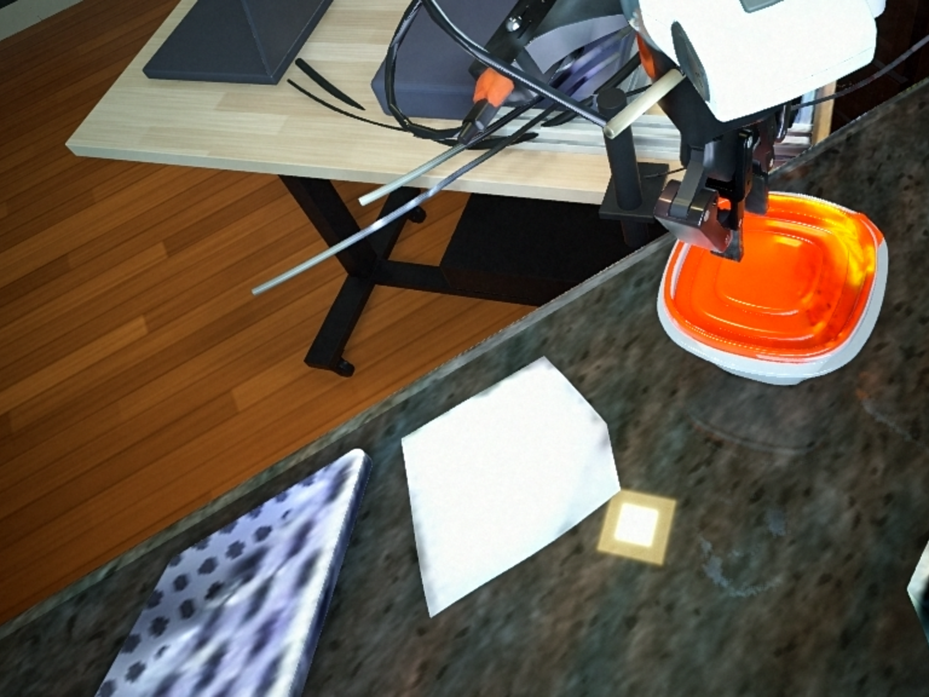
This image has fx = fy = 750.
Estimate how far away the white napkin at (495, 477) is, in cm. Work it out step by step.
Actual size: about 18.5 cm
Edge pixels: (413, 529), (598, 414)
Apparent size = sqrt((598 - 413)^2 + (529 - 414)^2) = 218 px
Distance from the camera = focal length * actual size / apparent size = 750 * 18.5 / 218 = 63.6 cm
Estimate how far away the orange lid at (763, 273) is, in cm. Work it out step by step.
Actual size: about 15.5 cm
Edge pixels: (673, 251), (867, 300)
Apparent size = sqrt((867 - 673)^2 + (300 - 251)^2) = 200 px
Distance from the camera = focal length * actual size / apparent size = 750 * 15.5 / 200 = 58.1 cm
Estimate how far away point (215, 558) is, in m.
0.629
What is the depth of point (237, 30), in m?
1.244
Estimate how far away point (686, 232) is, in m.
0.404
